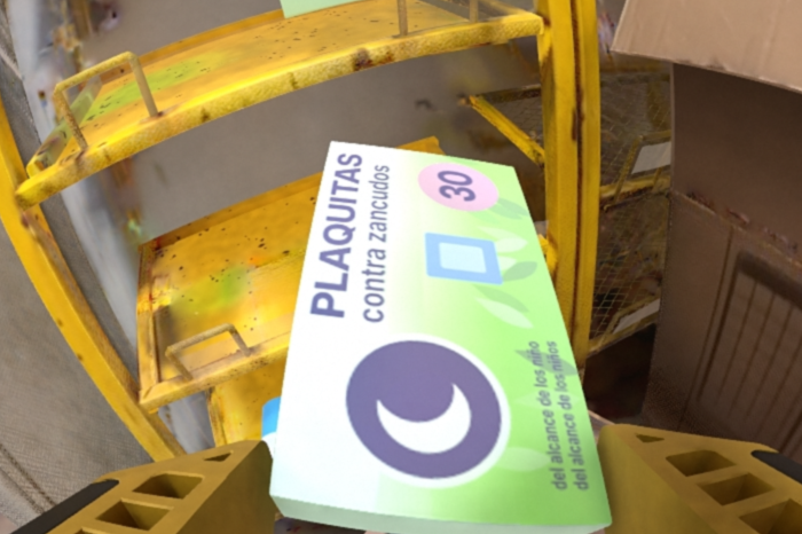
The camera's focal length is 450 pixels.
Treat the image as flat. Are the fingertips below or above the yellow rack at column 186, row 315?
Below.
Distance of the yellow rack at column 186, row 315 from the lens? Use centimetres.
30.8 cm.
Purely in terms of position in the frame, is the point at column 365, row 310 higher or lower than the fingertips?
Higher.
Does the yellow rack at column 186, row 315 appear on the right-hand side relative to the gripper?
No.
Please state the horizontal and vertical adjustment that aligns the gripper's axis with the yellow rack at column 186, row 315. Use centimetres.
17.9 cm left; 7.5 cm down.
